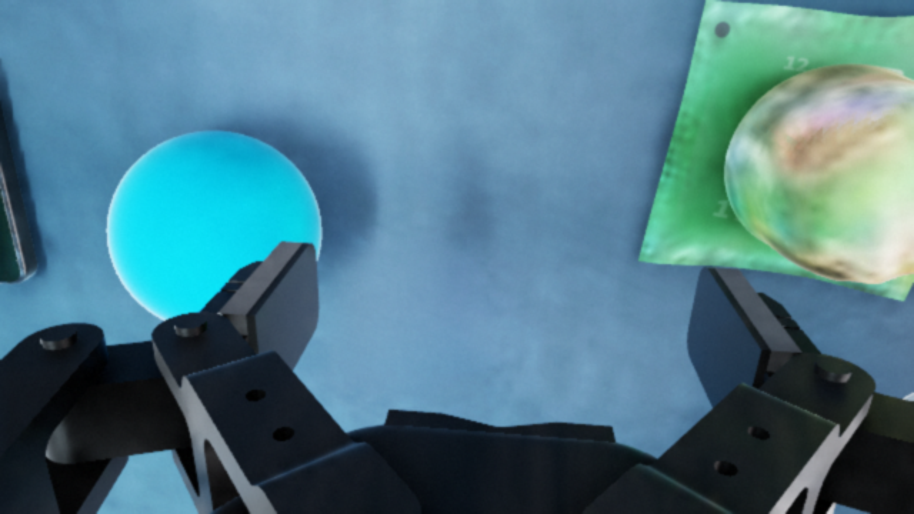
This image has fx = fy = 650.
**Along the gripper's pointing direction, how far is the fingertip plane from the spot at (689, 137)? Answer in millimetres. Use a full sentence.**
The spot at (689, 137) lies ahead of the gripper tips, along the gripper axis, by 78 millimetres.

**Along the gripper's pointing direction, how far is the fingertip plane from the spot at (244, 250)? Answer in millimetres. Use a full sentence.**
The spot at (244, 250) lies ahead of the gripper tips, along the gripper axis, by 23 millimetres.

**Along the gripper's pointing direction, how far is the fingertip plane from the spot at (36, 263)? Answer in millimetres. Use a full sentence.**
The spot at (36, 263) lies ahead of the gripper tips, along the gripper axis, by 78 millimetres.

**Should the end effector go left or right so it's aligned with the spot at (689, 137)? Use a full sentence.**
To reach the spot at (689, 137), the hand has to go right.

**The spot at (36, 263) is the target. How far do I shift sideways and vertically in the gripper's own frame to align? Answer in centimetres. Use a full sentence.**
The sideways and vertical offset from the gripper's axis to the spot at (36, 263) is 18.0 centimetres to the left and 3.6 centimetres down.

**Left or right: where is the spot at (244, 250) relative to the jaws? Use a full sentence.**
Relative to the end effector, the spot at (244, 250) falls on the left.

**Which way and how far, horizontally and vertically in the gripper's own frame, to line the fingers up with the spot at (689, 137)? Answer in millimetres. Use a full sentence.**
The in-plane displacement from the gripper axis to the spot at (689, 137) amounts to 59 millimetres to the right and 17 millimetres up.

